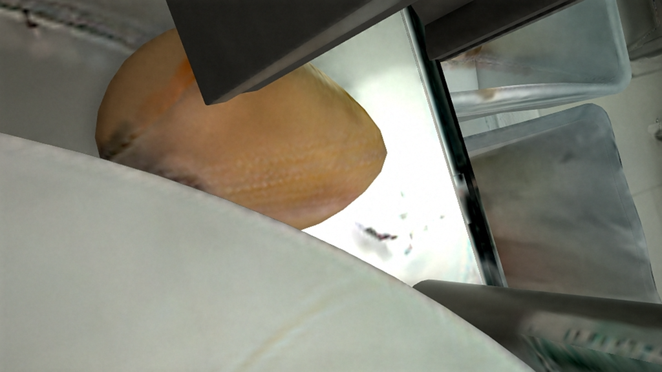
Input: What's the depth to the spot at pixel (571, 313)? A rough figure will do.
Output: roughly 13 cm
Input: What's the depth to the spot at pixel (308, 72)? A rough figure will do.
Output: roughly 15 cm
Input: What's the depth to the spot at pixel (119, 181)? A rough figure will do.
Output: roughly 6 cm
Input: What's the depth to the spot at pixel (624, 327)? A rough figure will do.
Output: roughly 11 cm
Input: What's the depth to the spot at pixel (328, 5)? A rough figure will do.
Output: roughly 7 cm
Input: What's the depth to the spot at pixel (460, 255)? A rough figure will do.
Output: roughly 21 cm
